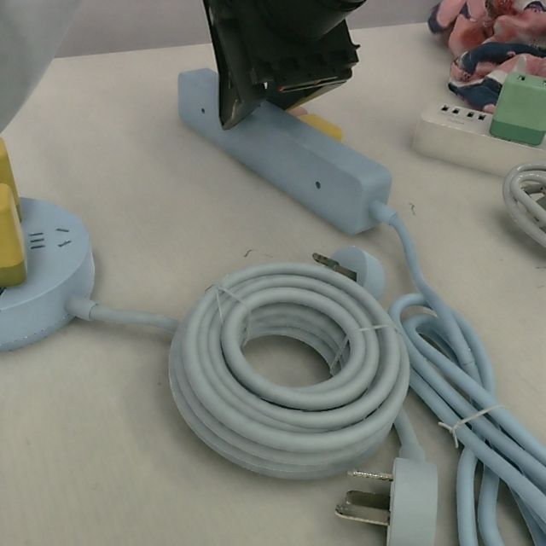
The point at x=90, y=274 lies at roughly 33.9cm from the camera.
Relative to the camera, the green cube plug at x=525, y=90 sits at a depth of 45.7cm.
Measured from the camera, the coiled cable at x=283, y=289 is 29.6cm away.
The long blue power strip at x=320, y=166 appears at a camera distance of 41.2cm.
The camera sees the bundled grey cable at x=523, y=171 at a depth of 41.8cm.
Out of the point at x=495, y=459 and the point at x=521, y=329, the one further from the camera is the point at x=521, y=329.
The range from the camera to the point at x=399, y=351 is 28.2cm.
